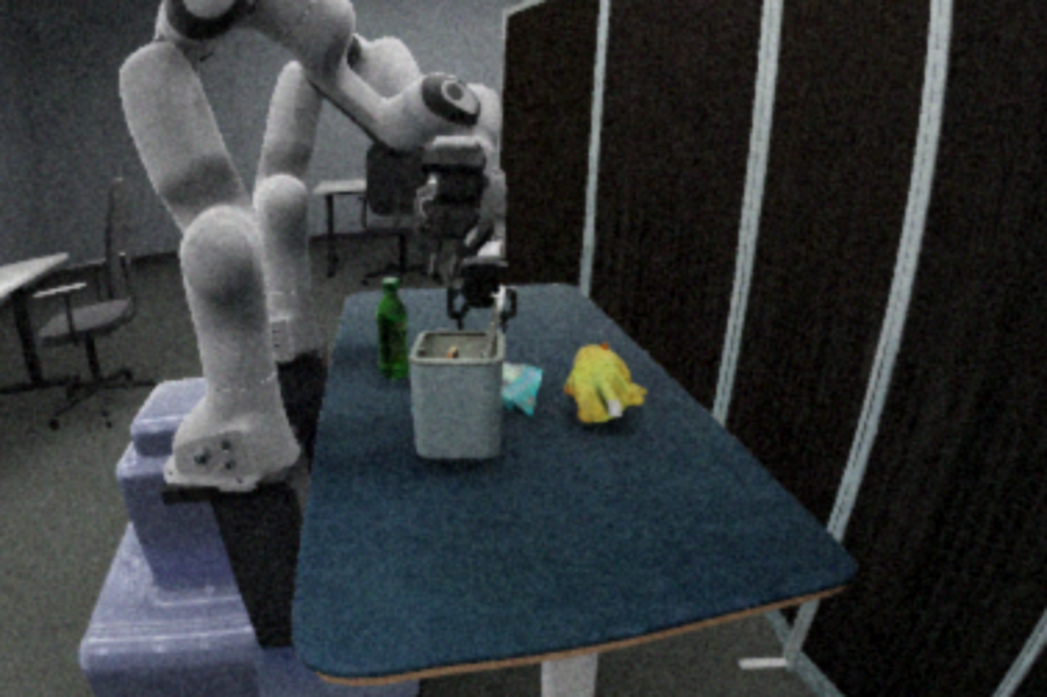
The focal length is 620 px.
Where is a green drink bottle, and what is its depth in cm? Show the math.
Location: (387, 320)
Opposite edges: (390, 294), (394, 380)
Size in pixels = √((394 - 390)² + (380 - 294)²) = 86 px
Actual size ≈ 17.0 cm
Distance = focal length · actual size / size in pixels = 620 · 17.0 / 86 = 122.6 cm
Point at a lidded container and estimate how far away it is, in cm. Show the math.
Location: (467, 417)
Opposite edges: (411, 372), (502, 372)
Size in pixels = 502 - 411 = 91 px
Actual size ≈ 13.3 cm
Distance = focal length · actual size / size in pixels = 620 · 13.3 / 91 = 90.6 cm
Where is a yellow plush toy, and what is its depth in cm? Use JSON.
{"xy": [592, 392], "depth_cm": 104.7}
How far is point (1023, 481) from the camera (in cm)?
86.3
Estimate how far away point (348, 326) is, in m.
1.469
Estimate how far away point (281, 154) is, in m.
1.066
